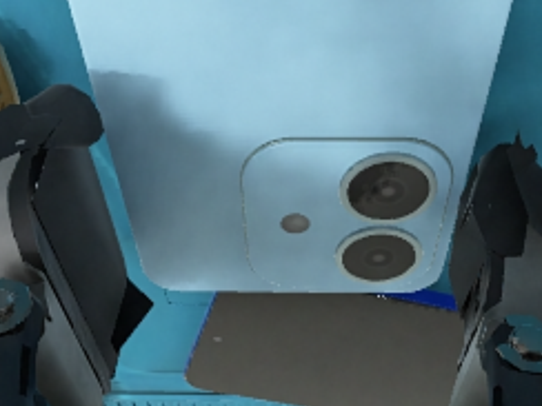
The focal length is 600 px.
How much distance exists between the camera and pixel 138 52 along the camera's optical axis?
0.107m

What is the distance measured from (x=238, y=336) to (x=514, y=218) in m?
0.111

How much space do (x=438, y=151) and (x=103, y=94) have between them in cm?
6.7

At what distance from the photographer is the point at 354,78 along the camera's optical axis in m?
0.109

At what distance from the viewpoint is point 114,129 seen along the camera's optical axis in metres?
0.120

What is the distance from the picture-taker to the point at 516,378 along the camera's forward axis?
0.254 ft

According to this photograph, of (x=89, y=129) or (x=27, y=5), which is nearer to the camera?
(x=89, y=129)

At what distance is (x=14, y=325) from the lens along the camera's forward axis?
77mm

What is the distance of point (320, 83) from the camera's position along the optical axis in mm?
110

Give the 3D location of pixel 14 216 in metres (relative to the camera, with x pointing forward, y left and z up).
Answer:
(0.085, 0.036, -0.002)

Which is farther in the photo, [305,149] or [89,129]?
[305,149]

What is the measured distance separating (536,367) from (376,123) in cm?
5.4

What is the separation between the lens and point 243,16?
3.96 inches

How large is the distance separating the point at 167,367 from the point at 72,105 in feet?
0.497

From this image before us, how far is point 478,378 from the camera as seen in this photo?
0.285ft

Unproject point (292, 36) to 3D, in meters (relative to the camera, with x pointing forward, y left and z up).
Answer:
(0.103, -0.004, 0.029)

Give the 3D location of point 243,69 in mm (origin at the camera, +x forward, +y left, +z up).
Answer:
(108, 5, 25)

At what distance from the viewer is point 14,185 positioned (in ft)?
0.285

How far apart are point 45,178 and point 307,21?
5.0 cm

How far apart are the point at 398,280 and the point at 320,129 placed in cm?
5.1
